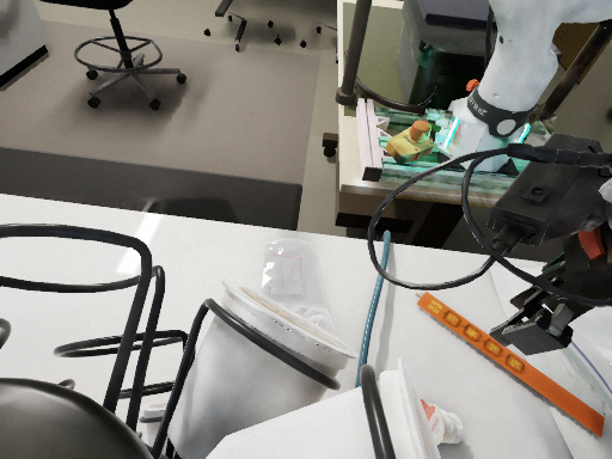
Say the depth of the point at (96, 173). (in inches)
It's about 69.0 inches away.
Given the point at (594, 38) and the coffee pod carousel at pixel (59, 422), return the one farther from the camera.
It would be the point at (594, 38).
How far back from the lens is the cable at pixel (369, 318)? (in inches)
That's 15.8 inches.
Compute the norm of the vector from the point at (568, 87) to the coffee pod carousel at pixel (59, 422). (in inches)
The distance is about 46.4 inches.
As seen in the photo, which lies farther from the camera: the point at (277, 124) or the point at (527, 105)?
The point at (277, 124) is deeper.
